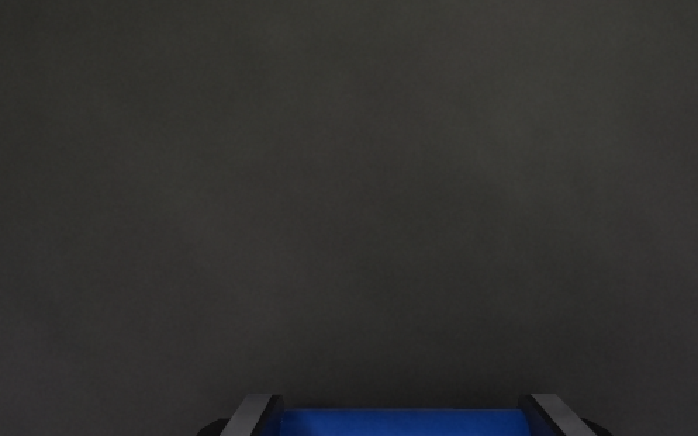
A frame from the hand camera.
distance camera pixel (47, 241)
Use m.
I'd estimate 0.13 meters.
Camera distance of pixel (159, 109) (m)?
About 0.13 meters from the camera.
Pixel (325, 89) — depth (m)?
Pixel (325, 89) sits about 0.12 meters away.
Need depth of pixel (597, 6) from the camera. Use m.
Pixel (597, 6) sits about 0.12 meters away.
From the viewpoint of this shot, is pixel (94, 376) under 0.09 meters away?
no
